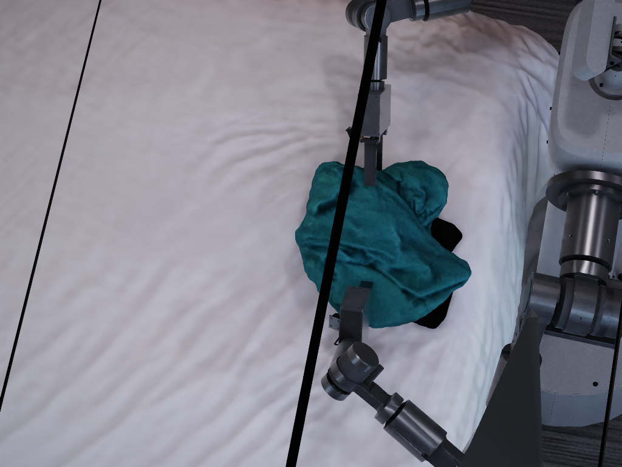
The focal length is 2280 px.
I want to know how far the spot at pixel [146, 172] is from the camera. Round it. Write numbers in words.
Four hundred sixty-five centimetres.
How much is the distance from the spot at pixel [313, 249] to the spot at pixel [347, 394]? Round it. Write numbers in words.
Forty-two centimetres.
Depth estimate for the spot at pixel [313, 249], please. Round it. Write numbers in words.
Four hundred forty-four centimetres.
